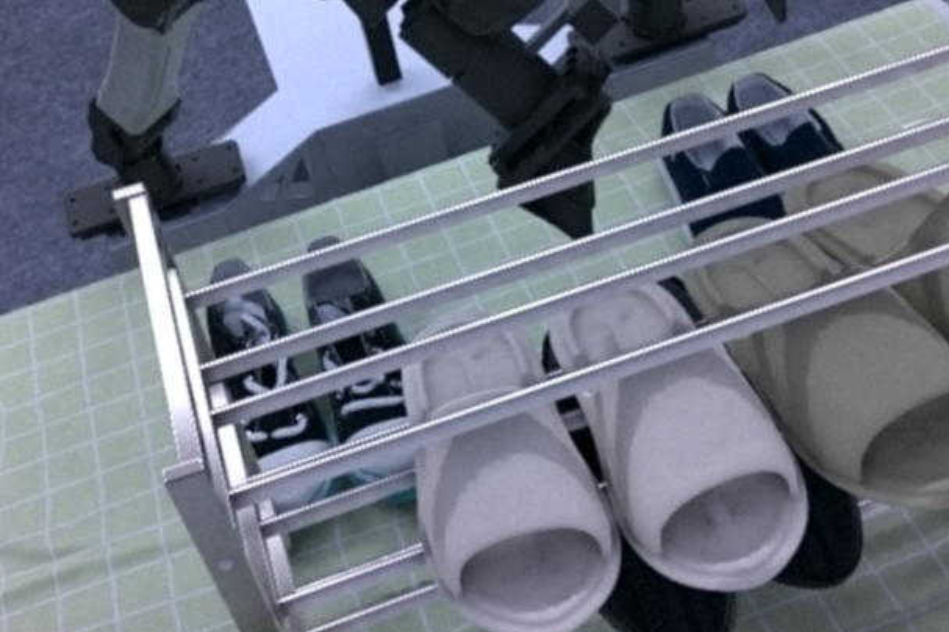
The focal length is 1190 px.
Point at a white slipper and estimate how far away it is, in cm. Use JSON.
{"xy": [698, 446], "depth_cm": 67.4}
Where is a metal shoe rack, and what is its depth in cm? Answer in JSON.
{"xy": [210, 501], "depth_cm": 57.1}
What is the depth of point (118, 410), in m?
1.114
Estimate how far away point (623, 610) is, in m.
0.786
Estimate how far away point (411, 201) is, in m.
1.249
